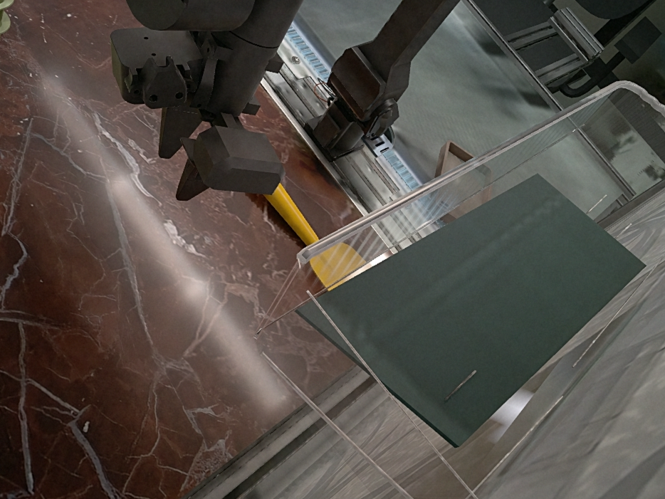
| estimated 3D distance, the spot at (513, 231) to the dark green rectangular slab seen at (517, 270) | 3.1 cm. |
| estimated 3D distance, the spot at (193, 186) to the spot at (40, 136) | 22.0 cm. |
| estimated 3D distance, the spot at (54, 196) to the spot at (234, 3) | 31.8 cm. |
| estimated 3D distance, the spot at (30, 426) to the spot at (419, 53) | 81.2 cm. |
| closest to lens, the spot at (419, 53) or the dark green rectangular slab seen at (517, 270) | The dark green rectangular slab seen at (517, 270). |
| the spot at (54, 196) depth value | 62.7 cm. |
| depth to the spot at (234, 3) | 40.9 cm. |
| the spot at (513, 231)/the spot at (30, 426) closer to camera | The spot at (513, 231). |
